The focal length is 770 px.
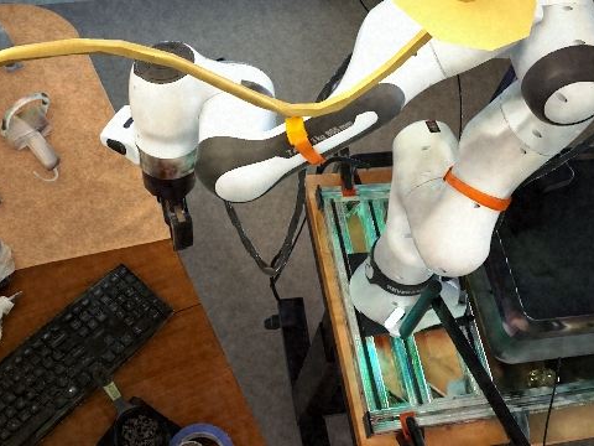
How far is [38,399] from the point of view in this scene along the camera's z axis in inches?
48.50

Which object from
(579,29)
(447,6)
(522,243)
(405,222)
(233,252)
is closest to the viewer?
(447,6)

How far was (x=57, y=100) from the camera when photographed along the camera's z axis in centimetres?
155.5

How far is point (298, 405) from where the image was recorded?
191.2 centimetres

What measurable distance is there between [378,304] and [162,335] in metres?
0.378

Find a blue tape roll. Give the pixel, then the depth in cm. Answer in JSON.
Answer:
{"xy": [224, 440], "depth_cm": 121.1}

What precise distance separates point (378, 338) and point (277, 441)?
73.6 cm

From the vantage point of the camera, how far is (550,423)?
1.391m

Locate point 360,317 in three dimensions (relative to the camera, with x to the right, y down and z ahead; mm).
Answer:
(117, 173, 1405)

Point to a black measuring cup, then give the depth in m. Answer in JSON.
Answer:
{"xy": [121, 410], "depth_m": 1.191}

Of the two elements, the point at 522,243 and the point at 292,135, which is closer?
the point at 292,135

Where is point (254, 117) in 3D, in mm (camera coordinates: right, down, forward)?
(-50, -124, 909)

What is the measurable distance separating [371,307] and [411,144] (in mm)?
357

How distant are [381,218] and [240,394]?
453 mm

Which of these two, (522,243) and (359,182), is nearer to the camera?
(522,243)

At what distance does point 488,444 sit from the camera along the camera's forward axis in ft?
4.445

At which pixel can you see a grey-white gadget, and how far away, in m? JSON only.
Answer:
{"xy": [12, 129], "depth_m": 1.462}

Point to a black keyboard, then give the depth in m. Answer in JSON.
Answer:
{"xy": [87, 338], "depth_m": 1.296}

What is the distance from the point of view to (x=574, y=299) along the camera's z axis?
1.286 metres

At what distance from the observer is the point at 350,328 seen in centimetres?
139.2

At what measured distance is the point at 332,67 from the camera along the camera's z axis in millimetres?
2748
